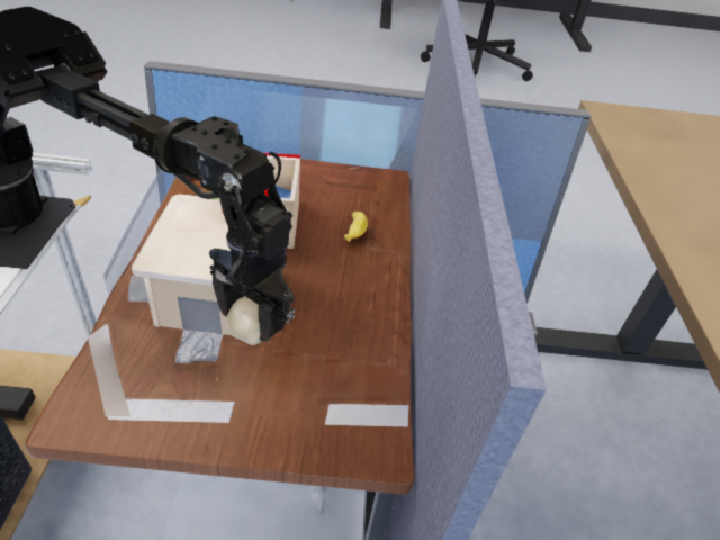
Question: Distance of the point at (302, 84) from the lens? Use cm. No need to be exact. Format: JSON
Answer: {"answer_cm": 107}

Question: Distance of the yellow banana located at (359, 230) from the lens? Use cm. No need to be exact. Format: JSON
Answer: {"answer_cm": 85}

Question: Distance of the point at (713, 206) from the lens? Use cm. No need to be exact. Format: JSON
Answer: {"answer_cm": 101}

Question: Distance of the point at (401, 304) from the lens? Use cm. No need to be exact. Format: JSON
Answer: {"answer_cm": 77}

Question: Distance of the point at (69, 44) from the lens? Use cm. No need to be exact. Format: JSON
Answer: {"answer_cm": 54}

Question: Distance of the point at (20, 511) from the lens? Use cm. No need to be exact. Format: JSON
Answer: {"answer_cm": 105}

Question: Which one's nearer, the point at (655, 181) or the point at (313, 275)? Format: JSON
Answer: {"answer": "point at (313, 275)"}

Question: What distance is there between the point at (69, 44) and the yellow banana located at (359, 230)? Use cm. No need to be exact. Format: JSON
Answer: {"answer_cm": 45}

